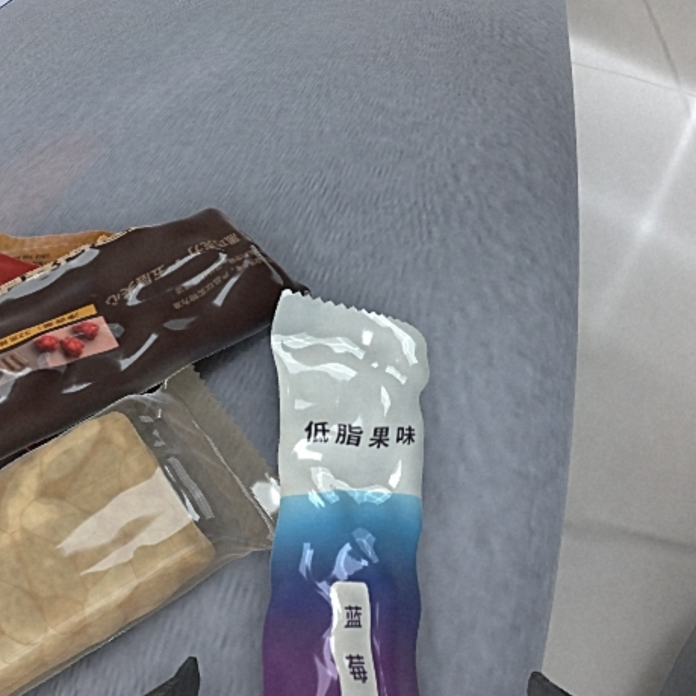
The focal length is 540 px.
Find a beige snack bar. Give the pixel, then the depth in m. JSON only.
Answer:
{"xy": [6, 571], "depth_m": 0.082}

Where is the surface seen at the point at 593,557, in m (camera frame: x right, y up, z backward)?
(0.207, -0.176, -0.403)

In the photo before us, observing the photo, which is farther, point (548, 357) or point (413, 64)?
point (413, 64)

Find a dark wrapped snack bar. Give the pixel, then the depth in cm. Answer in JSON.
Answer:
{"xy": [111, 294], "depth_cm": 12.1}

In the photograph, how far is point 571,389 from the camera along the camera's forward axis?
15.7 centimetres

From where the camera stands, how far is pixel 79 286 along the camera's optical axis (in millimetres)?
121

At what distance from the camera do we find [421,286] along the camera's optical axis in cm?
14.7

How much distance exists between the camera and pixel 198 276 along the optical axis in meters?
0.130

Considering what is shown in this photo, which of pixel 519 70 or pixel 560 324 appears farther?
pixel 519 70

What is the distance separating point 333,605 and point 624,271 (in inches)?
22.94

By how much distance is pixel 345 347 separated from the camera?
0.130 meters

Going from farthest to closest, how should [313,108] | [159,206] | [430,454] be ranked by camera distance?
[313,108] → [159,206] → [430,454]

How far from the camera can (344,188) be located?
6.64 inches

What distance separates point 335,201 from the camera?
0.165 metres

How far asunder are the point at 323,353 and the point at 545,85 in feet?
0.602

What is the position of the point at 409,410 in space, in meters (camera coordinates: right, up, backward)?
(0.014, -0.014, -0.122)

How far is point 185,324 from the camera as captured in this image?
12.2 centimetres

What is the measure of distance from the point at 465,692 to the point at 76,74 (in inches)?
12.00

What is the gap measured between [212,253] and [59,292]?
4.0 cm
